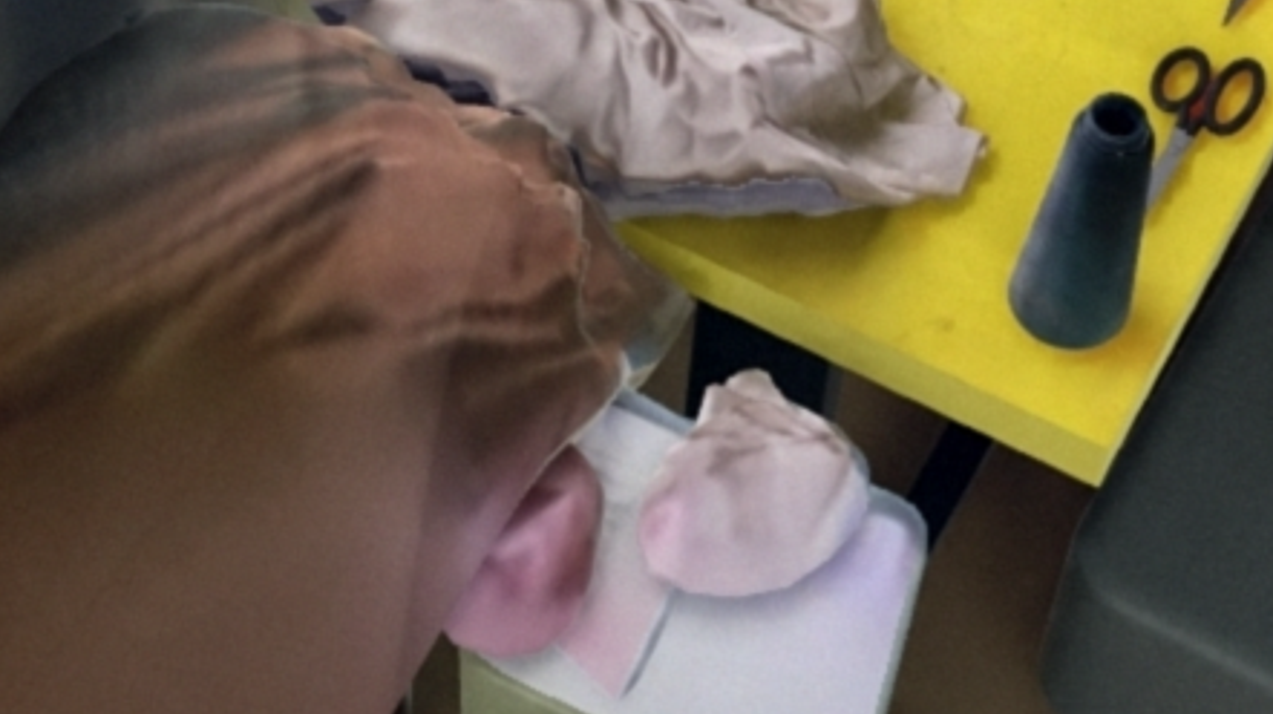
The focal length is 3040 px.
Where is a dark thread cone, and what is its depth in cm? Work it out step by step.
Position in the image: (1084, 243)
Opposite edges: (1041, 201), (1140, 241)
Apparent size = √((1140 − 1041)² + (241 − 201)²) = 107 px
Real size ≈ 6.1 cm
Distance = focal length × real size ÷ apparent size = 3040 × 6.1 ÷ 107 = 173.3 cm
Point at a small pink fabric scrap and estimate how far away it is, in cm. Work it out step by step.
Position in the image: (796, 470)
Opposite edges: (668, 447), (831, 553)
Apparent size = √((831 − 668)² + (553 − 447)²) = 194 px
Real size ≈ 10.7 cm
Distance = focal length × real size ÷ apparent size = 3040 × 10.7 ÷ 194 = 167.7 cm
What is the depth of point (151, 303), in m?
1.600
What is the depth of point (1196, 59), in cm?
193.8
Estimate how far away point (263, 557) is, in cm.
155.0
